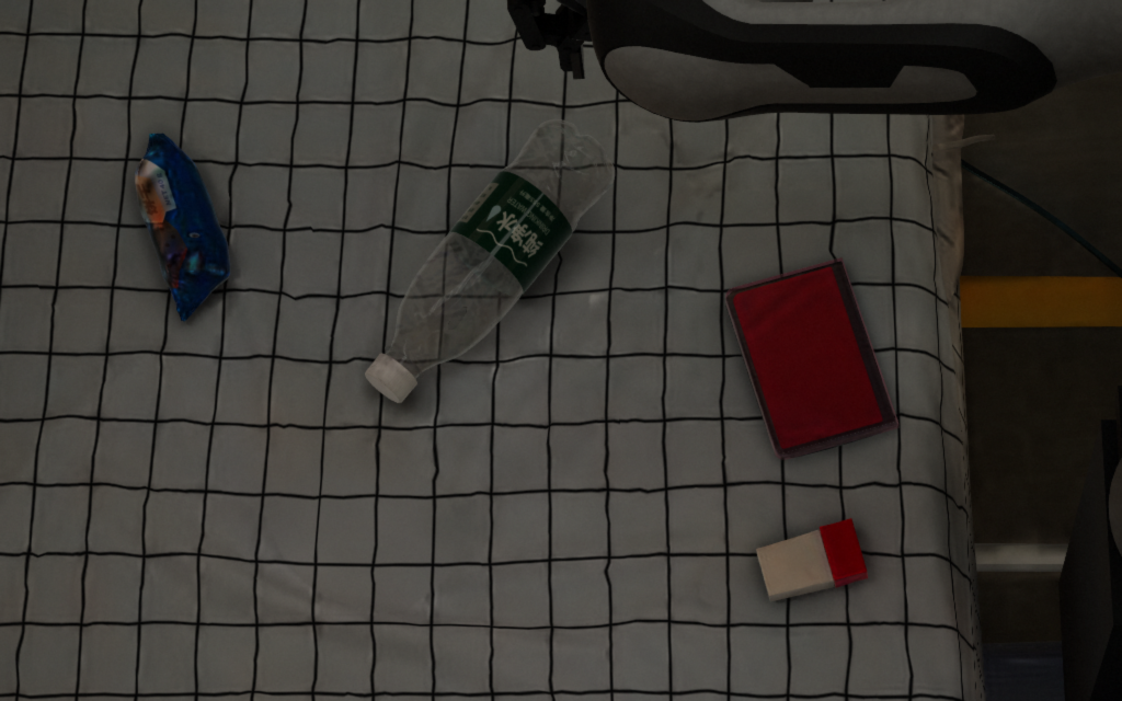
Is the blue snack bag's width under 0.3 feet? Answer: yes
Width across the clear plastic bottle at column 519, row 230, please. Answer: 0.2 feet
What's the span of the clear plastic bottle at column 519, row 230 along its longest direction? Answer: 0.6 feet
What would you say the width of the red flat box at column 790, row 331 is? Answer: 0.3 feet
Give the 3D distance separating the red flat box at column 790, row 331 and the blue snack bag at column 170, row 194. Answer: 1.4 feet
